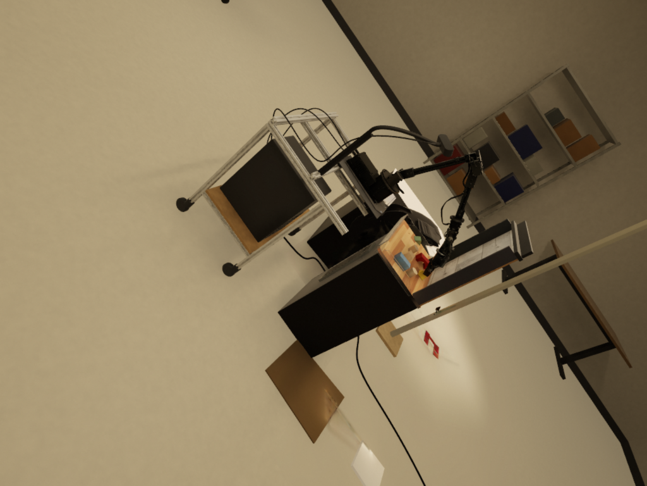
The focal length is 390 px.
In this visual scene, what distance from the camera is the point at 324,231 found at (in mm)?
1988

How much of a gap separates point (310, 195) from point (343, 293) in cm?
39.9

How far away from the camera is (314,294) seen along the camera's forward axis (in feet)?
4.99

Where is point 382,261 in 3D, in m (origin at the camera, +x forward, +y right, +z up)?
(1.363, 0.205, -0.063)

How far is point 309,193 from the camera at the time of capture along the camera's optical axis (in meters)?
1.32

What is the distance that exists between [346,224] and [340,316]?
1.861 feet

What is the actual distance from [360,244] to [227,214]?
76.4 centimetres

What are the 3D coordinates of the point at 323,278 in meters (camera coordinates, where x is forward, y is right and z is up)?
(1.619, -0.001, -0.147)

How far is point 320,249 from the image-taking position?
2039 millimetres

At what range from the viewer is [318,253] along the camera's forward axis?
2055mm

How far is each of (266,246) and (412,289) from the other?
538mm

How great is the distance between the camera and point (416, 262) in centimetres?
154.6

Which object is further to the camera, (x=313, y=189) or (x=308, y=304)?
(x=308, y=304)

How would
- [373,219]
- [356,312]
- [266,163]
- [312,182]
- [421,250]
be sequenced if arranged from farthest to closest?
[373,219] → [421,250] → [356,312] → [266,163] → [312,182]

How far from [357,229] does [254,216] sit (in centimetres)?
62.5

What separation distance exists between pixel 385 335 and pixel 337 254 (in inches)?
20.89

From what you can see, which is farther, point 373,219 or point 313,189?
point 373,219

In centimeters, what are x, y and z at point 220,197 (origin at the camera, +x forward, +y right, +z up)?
(144.0, -37.6, 16.8)

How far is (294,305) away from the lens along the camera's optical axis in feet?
5.17

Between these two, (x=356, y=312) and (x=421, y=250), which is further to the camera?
(x=421, y=250)

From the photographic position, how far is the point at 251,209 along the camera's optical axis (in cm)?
143.0

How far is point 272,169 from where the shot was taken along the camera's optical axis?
134.4cm

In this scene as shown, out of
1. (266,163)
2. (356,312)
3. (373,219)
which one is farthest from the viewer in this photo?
(373,219)
